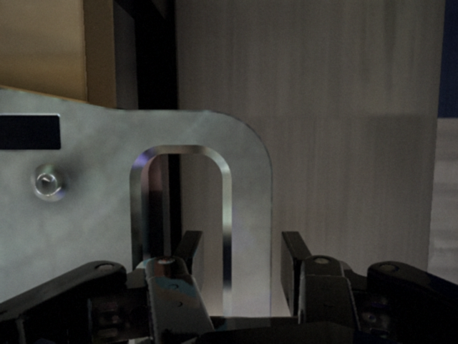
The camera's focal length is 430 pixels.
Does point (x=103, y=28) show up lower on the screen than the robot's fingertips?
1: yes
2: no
2
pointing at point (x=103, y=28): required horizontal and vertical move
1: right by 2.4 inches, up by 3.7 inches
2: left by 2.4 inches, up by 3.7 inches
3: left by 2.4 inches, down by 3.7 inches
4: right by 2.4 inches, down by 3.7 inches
2
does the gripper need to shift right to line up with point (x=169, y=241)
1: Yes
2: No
2
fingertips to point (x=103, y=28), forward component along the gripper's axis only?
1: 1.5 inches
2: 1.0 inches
2
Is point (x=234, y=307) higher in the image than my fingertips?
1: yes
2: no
2
